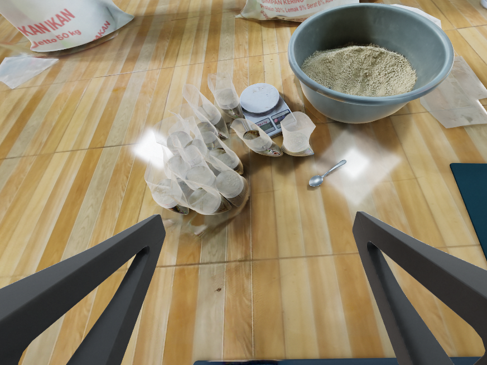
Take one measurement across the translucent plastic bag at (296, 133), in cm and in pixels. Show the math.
Actual size ≈ 7.0 cm
Opposite edges: (282, 133), (311, 133)
Apparent size = 311 − 282 = 29 px
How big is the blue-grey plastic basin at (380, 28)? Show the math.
Actual size ≈ 42.1 cm
Opposite edges: (302, 90), (434, 22)
Apparent size = √((434 − 302)² + (90 − 22)²) = 148 px
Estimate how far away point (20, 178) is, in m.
0.693
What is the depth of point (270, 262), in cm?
49.5
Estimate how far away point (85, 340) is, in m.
0.072
